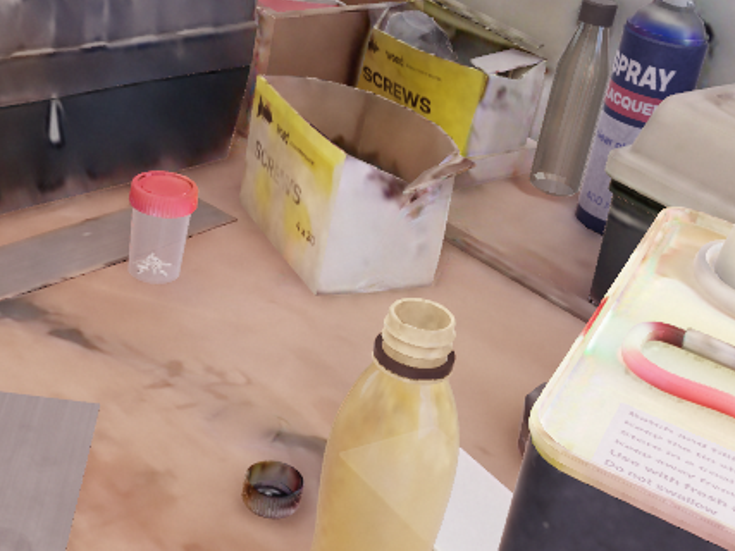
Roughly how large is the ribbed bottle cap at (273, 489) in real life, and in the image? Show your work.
Actual size ≈ 2.9 cm
Edges: (242, 483), (301, 495)
Size in pixels = sqrt((301 - 242)^2 + (495 - 483)^2) = 60 px
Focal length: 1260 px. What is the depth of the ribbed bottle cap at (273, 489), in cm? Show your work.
Distance = focal length * actual size / size in pixels = 1260 * 2.9 / 60 = 60.9 cm
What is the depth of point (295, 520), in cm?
61.9
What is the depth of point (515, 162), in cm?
108.3
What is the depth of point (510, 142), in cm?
107.3
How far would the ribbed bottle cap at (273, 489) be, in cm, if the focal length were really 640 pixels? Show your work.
Distance = focal length * actual size / size in pixels = 640 * 2.9 / 60 = 30.9 cm
